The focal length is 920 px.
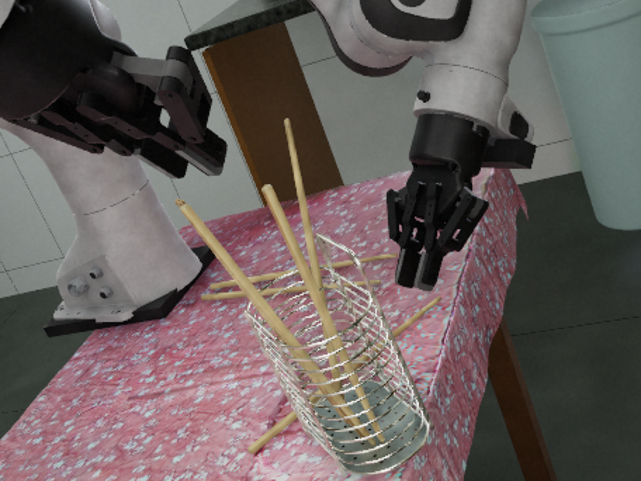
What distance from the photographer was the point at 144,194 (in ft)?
3.934

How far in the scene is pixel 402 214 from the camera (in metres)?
0.983

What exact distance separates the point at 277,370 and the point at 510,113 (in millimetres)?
370

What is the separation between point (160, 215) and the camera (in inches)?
48.10

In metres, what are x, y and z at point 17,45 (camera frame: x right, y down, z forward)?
(-0.134, -0.086, 0.408)

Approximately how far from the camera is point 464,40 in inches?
36.22

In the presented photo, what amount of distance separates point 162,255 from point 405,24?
484 mm

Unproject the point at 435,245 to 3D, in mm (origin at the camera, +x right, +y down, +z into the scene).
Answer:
(114, 5, 920)

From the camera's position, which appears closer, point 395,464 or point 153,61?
point 153,61

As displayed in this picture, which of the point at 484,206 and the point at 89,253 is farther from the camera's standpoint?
the point at 89,253

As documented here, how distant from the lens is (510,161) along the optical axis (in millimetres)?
951

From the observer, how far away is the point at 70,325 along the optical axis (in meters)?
1.247

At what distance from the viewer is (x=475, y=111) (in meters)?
0.914

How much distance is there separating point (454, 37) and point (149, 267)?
0.515 meters

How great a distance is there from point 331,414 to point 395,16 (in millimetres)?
383

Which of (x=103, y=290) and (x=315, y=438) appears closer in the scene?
(x=315, y=438)

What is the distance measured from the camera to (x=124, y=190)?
117.6 cm

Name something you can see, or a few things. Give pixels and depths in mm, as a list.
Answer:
- wooden chopstick (267, 193): 612 mm
- silver wire utensil holder (346, 459): 761 mm
